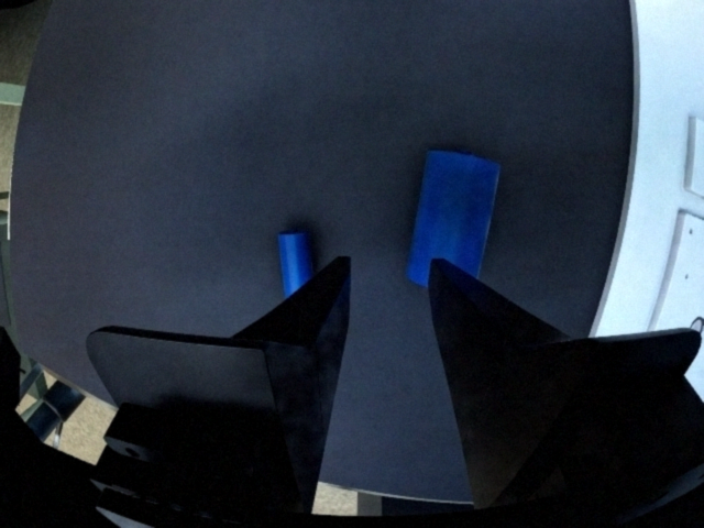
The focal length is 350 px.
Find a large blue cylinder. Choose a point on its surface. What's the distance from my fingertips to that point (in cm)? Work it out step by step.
Where the fingertips would meet: pixel (390, 272), depth ≈ 11.1 cm
Large blue cylinder: pixel (459, 202), depth ≈ 13.3 cm
Ahead = object depth - fingertip depth = 13.3 - 11.1 = 2.2 cm
Right of the fingertips ≈ 3.1 cm
Down from the fingertips ≈ -2.7 cm
Distance = √(ahead² + right² + down²) = √(2.2² + 3.1² + (-2.7)²) = 4.7 cm
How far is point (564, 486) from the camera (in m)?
0.037
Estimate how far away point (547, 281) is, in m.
0.173
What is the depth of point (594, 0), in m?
0.129
